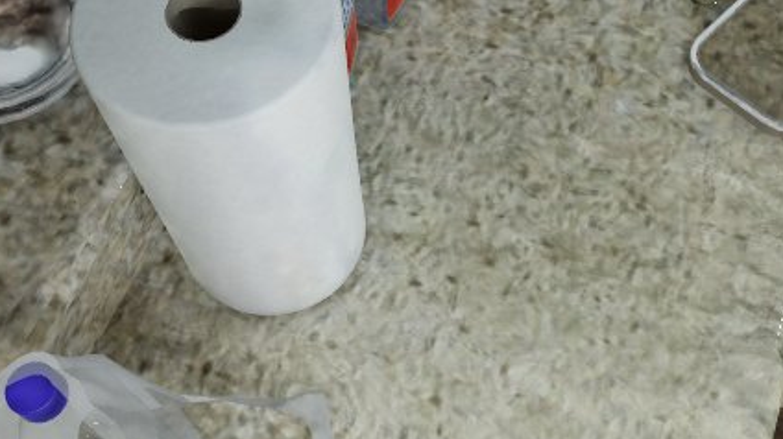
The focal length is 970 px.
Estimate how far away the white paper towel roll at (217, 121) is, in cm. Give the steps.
Physical size ≈ 14.2 cm
Opposite edges: (133, 169), (345, 50)
Size in the image = sqrt((345 - 133)^2 + (169 - 50)^2) = 243 px
Distance = focal length * physical size / size in the image = 970 * 14.2 / 243 = 56.7 cm
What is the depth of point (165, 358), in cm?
73.0
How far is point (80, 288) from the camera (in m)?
0.684
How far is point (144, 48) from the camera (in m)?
0.516
